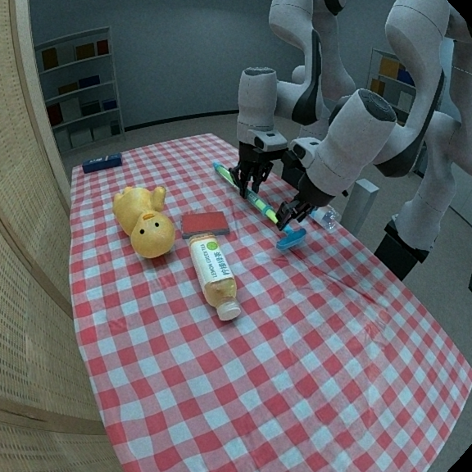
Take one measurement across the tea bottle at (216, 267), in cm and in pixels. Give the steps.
Actual size ≈ 6.1 cm
Opposite edges: (197, 275), (228, 264)
Apparent size = √((228 − 197)² + (275 − 264)²) = 33 px
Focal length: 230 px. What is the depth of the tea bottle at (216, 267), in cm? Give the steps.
Distance = focal length × actual size / apparent size = 230 × 6.1 / 33 = 42.5 cm
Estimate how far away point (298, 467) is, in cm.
20.4
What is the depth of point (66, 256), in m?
0.859
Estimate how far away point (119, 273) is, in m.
0.485
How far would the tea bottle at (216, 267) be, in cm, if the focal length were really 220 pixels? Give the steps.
Distance = focal length × actual size / apparent size = 220 × 6.1 / 33 = 40.7 cm
